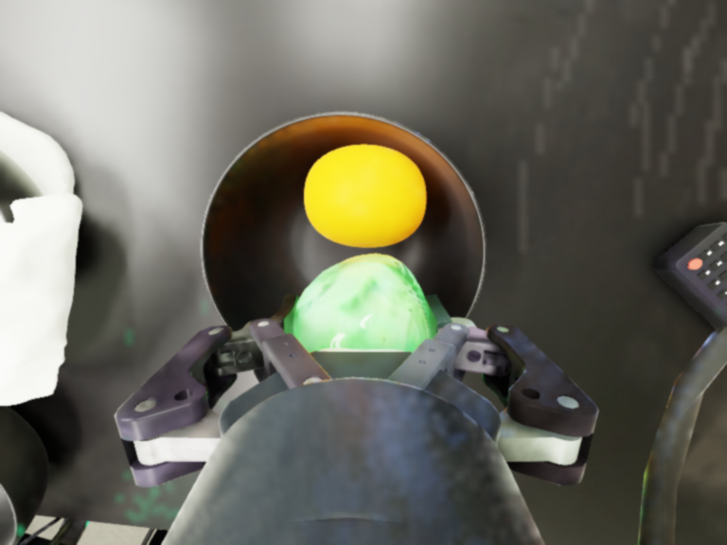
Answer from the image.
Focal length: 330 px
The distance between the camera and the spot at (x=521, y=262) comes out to 271 millimetres.
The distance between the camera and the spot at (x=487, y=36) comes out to 225 millimetres.
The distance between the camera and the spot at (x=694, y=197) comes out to 257 millimetres.
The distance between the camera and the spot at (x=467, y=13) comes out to 221 millimetres.
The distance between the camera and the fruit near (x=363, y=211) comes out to 179 millimetres.
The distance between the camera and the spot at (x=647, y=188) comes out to 255 millimetres.
